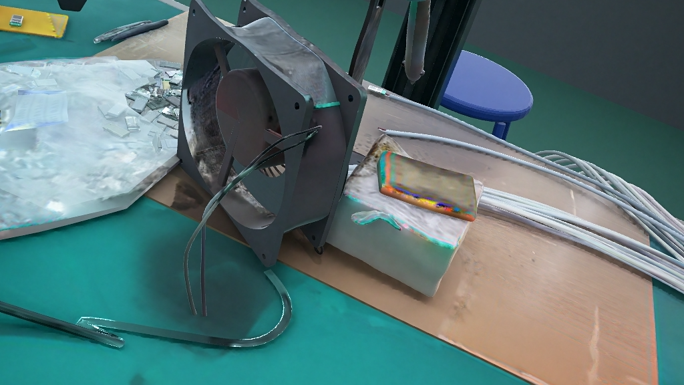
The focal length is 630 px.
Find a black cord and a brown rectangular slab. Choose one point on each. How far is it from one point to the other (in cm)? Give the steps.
Black cord: pixel (87, 331), depth: about 30.3 cm
Brown rectangular slab: pixel (415, 175), depth: about 38.3 cm
Difference in the image plane: about 18.3 cm
Depth difference = 38.3 - 30.3 = 8.0 cm
Distance = sqrt(difference in the image plane^2 + depth difference^2) = sqrt(18.3^2 + 8.0^2) = 20.0 cm
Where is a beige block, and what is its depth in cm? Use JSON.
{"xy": [389, 238], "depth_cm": 36.5}
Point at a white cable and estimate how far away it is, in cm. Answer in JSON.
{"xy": [498, 155], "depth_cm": 55.2}
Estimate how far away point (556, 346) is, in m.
0.38
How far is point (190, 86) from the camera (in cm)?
39.8
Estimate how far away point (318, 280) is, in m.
0.38
